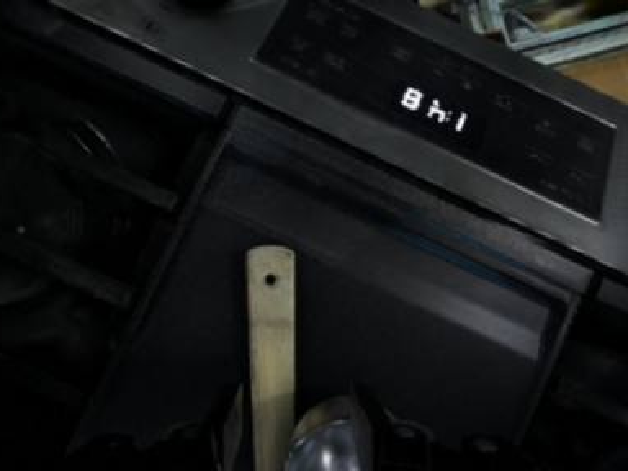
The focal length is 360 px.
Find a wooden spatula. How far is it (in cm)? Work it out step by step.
Location: (265, 334)
Opposite edges: (250, 358), (294, 358)
Apparent span = 294 − 250 = 44 px
Physical span ≈ 2.4 cm
Distance = focal length × physical span / apparent span = 360 × 2.4 / 44 = 19.6 cm
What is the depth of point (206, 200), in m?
0.210
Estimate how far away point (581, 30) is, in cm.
41.5
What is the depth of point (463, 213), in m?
0.210
